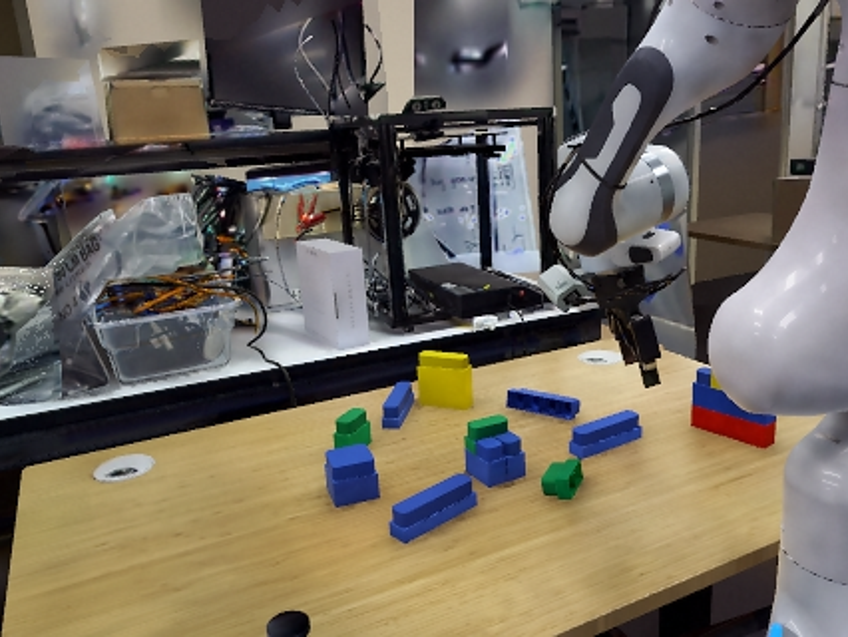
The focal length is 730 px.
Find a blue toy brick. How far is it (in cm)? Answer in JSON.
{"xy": [486, 458], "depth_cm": 102.6}
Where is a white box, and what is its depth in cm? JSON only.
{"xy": [321, 289], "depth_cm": 157.8}
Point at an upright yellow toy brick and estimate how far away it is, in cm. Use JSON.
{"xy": [444, 377], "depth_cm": 130.7}
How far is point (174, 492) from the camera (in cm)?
106.3
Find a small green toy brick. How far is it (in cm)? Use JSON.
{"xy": [566, 488], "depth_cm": 98.0}
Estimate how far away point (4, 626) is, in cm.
78.8
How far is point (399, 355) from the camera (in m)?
1.575
